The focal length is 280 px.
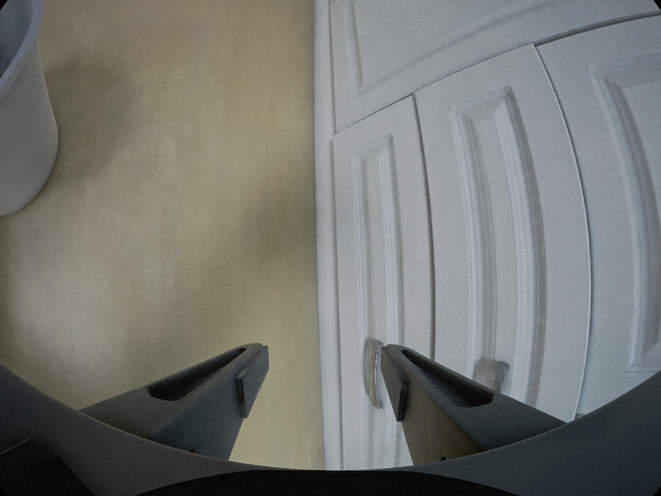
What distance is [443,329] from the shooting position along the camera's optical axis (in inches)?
11.80

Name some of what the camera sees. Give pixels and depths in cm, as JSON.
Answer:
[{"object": "cabinet drawer", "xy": [503, 265], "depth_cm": 24.8}]

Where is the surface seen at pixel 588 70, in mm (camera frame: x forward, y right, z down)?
(158, 266, -182)

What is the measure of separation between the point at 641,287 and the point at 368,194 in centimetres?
37.2

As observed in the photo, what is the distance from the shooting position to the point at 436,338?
0.305 meters

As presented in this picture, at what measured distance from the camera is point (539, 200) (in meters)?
0.216

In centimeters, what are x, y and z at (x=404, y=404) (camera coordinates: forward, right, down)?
(6.0, 1.8, 3.9)

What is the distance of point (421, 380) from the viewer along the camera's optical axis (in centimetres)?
5.4

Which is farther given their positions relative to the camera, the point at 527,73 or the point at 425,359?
the point at 527,73

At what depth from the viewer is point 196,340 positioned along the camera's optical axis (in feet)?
1.256

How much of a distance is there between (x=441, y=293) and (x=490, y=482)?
12.65 inches

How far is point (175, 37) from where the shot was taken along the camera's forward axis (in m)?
0.368

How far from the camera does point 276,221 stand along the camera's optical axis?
490 mm

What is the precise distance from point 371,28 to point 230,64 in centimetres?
27.8

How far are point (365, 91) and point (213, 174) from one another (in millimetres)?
291

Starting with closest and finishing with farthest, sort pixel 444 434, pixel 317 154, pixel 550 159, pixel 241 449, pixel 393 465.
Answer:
pixel 444 434 → pixel 550 159 → pixel 393 465 → pixel 241 449 → pixel 317 154

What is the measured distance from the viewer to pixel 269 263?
475 millimetres

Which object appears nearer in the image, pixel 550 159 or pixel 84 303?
pixel 550 159
